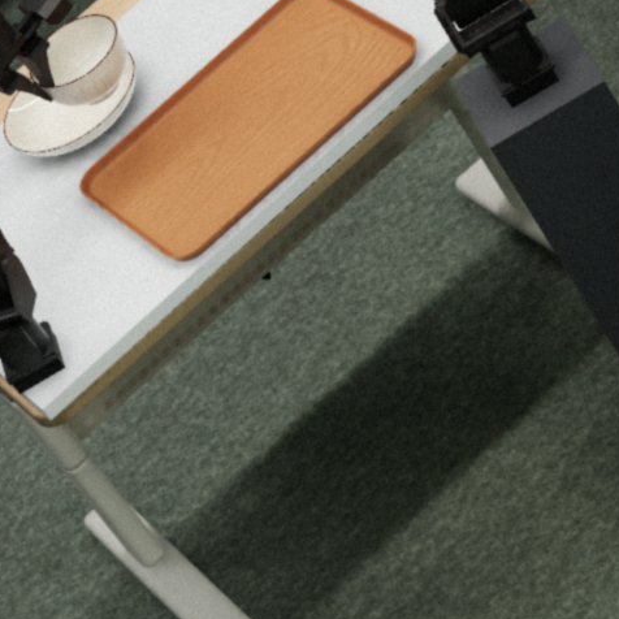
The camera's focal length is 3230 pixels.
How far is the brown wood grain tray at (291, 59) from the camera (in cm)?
372.7
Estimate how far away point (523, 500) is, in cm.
398.6
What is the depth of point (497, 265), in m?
4.321
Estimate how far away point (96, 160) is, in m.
3.781
